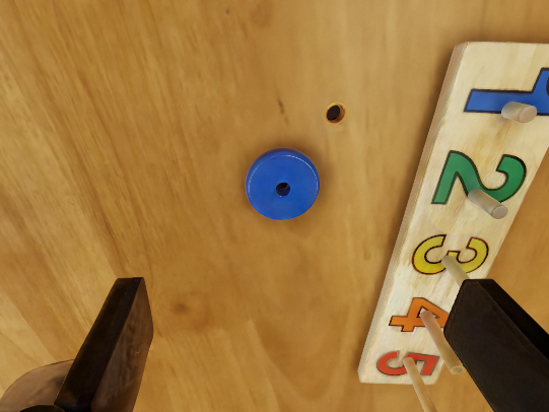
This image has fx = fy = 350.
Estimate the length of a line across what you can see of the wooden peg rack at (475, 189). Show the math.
Real size ≈ 21.0 cm
Edges: (399, 383), (526, 42)
Apparent size = √((526 − 399)² + (383 − 42)²) = 364 px
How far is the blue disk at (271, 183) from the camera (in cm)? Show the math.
Real size ≈ 3.7 cm
Edges: (245, 183), (319, 183)
Apparent size = 319 − 245 = 74 px
Distance = focal length × real size ÷ apparent size = 350 × 3.7 ÷ 74 = 17.5 cm
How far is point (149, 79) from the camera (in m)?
0.162
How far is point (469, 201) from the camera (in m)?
0.178
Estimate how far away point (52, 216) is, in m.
0.199
